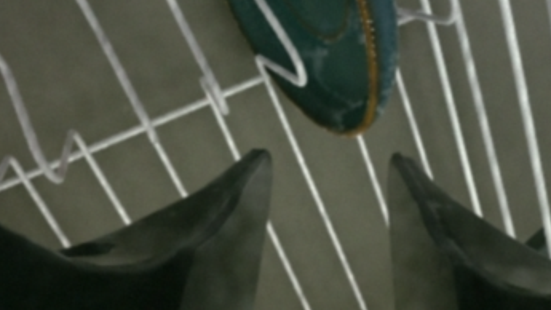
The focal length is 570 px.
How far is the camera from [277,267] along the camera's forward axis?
13.60 inches

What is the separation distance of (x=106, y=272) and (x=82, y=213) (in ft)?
0.88

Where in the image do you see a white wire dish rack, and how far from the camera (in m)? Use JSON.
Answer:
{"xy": [85, 151], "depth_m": 0.268}

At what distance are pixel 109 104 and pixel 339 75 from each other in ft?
0.41

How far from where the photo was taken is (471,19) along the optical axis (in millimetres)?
296

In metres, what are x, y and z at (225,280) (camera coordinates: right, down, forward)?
(-0.008, 0.022, 0.103)

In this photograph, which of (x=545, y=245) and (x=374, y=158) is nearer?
(x=374, y=158)

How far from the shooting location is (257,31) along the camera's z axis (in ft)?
0.88

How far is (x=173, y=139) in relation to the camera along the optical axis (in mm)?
303

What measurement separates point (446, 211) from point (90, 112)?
22.7 centimetres

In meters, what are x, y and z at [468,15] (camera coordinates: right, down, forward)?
(0.104, -0.075, 0.295)

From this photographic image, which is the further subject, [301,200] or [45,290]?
[301,200]

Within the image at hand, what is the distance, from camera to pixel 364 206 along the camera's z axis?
0.34 meters

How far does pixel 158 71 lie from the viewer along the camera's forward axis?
287 mm

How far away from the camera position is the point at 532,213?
0.36 meters

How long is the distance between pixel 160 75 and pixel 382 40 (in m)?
0.16

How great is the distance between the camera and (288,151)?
314mm

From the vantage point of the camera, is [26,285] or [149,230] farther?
[149,230]
